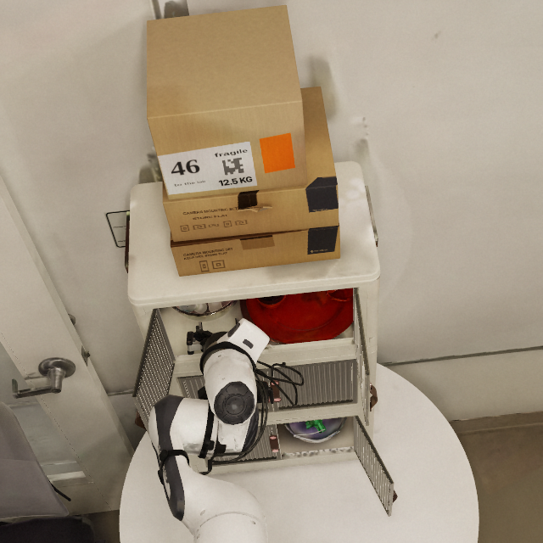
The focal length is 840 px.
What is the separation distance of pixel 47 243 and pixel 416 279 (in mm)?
939

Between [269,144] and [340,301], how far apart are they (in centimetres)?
57.4

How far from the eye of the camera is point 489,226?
206.1 cm

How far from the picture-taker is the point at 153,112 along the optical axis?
128.2 cm

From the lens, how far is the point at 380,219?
2006 mm

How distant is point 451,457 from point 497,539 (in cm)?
75.9

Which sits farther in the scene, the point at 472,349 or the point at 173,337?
the point at 472,349

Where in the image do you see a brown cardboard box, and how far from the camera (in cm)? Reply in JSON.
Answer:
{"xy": [242, 246], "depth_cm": 152.6}

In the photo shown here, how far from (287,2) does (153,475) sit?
129.9 cm

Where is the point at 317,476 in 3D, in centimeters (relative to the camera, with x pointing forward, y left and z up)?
(219.6, -12.0, -53.4)

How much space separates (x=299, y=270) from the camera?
1.572 meters

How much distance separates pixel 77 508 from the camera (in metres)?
2.885

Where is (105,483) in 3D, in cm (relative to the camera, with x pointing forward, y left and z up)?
(274.3, 53.9, -68.8)

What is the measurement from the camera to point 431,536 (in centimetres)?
208.0

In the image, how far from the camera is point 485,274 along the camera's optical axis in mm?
2223

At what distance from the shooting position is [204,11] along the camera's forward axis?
150.3 centimetres

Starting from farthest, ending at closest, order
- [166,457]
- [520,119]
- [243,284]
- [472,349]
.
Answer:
[472,349]
[520,119]
[243,284]
[166,457]
